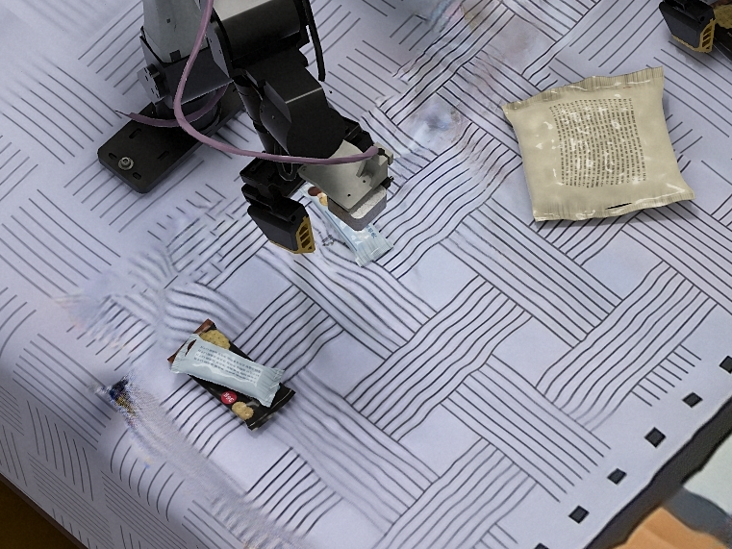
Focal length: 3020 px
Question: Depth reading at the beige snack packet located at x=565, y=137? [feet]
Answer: Approx. 9.9 feet

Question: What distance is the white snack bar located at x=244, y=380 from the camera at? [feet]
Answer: Approx. 9.5 feet

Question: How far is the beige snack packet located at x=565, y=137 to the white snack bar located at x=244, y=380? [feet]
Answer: Approx. 1.4 feet

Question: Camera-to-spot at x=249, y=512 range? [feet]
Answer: Approx. 9.4 feet

